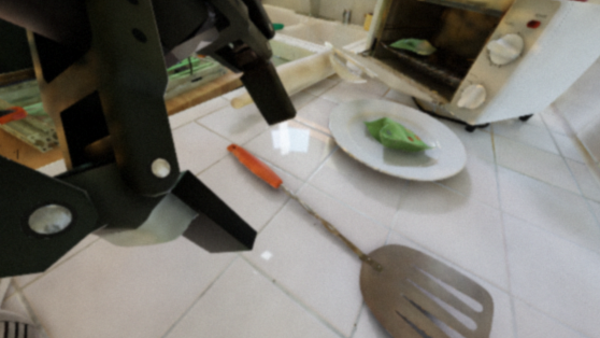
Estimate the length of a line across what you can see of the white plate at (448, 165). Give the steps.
Real size ≈ 20.4 cm
Edge pixels: (329, 117), (465, 162)
Size in the image = √((465 - 329)² + (162 - 117)²) = 143 px
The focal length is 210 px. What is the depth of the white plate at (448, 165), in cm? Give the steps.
Distance from the camera = focal length · real size / size in the image = 210 · 20.4 / 143 = 30.0 cm
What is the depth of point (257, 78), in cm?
12.6
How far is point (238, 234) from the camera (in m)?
0.071
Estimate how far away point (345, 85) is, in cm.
50.8
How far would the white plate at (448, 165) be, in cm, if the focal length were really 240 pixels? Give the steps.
Distance from the camera = focal length · real size / size in the image = 240 · 20.4 / 143 = 34.2 cm
